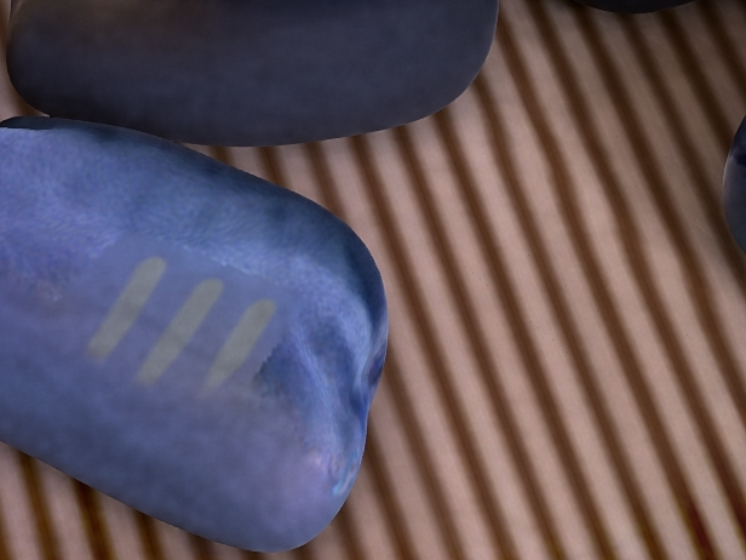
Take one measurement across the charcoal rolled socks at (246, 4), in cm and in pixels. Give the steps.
Real span: about 8.7 cm
Opposite edges: (11, 4), (498, 4)
Span in the image = 498 - 11 = 487 px
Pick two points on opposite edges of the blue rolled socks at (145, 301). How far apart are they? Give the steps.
Real span: about 5.7 cm
Opposite edges: (73, 477), (207, 155)
Span in the image = sqrt((207 - 73)^2 + (477 - 155)^2) = 349 px
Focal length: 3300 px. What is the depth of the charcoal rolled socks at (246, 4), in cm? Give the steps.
Distance = focal length * real span / span in the image = 3300 * 8.7 / 487 = 59.0 cm
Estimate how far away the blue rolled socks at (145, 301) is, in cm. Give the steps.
Distance = focal length * real span / span in the image = 3300 * 5.7 / 349 = 53.9 cm
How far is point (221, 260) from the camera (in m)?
0.528
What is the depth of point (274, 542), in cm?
52.9
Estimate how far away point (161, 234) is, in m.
0.531
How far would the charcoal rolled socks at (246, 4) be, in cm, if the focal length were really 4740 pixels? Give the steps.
Distance = focal length * real span / span in the image = 4740 * 8.7 / 487 = 84.7 cm
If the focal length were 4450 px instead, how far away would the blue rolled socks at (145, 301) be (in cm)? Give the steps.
Distance = focal length * real span / span in the image = 4450 * 5.7 / 349 = 72.7 cm
